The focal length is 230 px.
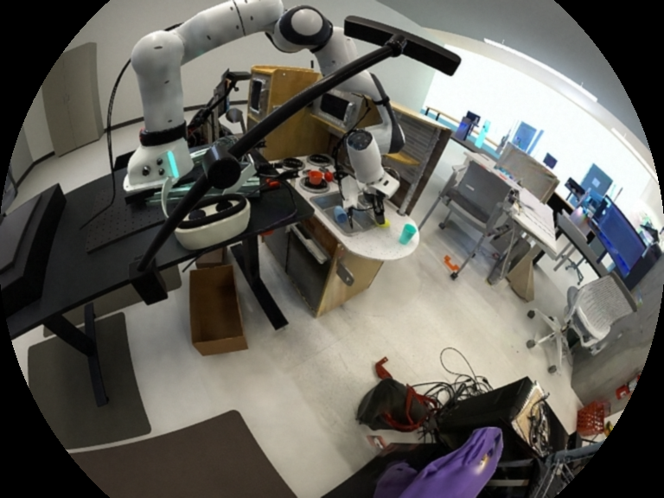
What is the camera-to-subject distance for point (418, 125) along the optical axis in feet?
2.43

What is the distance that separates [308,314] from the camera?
116.8 cm

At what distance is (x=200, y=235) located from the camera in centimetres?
41.4

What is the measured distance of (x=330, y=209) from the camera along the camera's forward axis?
986 mm

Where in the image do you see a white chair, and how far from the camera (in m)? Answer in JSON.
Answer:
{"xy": [581, 304], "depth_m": 0.907}

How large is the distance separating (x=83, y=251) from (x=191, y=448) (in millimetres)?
850

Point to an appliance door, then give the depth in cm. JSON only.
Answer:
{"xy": [262, 83], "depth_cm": 81.2}

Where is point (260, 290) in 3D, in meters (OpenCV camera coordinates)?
(-0.361, 0.208, 1.115)

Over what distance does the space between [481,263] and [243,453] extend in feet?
7.28

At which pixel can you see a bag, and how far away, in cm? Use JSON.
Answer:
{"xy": [389, 401], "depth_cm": 64.6}

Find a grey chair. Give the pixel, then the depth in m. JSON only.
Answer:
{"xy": [487, 199], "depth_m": 1.133}

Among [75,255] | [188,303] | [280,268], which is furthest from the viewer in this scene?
[280,268]

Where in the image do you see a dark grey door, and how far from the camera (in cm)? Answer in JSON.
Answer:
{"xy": [309, 277], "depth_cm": 106.2}

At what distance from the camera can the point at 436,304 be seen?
4.532ft

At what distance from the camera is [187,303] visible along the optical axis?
1.03 m

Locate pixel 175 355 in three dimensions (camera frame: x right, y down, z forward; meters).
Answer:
(-0.742, 0.505, 0.829)

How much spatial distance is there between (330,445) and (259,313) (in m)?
0.73

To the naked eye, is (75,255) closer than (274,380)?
Yes

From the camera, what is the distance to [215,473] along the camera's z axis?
0.52 meters

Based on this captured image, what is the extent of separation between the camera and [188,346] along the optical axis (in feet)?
2.90

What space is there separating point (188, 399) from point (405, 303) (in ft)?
4.21

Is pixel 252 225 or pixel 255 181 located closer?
pixel 252 225
